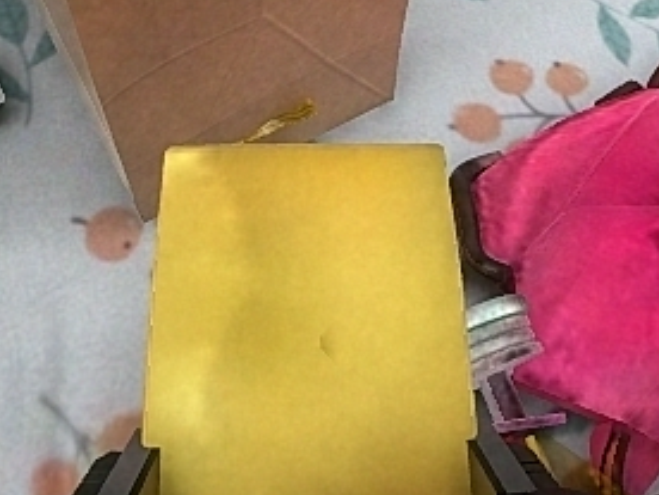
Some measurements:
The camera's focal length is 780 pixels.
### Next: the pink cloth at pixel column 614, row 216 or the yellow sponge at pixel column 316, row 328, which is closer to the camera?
yellow sponge

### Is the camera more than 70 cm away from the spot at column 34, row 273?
No.

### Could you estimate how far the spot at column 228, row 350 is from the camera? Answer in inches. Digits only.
5.7

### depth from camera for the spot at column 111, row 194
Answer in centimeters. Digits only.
28.3

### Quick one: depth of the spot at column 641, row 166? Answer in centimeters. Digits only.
25.7

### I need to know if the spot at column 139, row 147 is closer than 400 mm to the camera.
Yes.

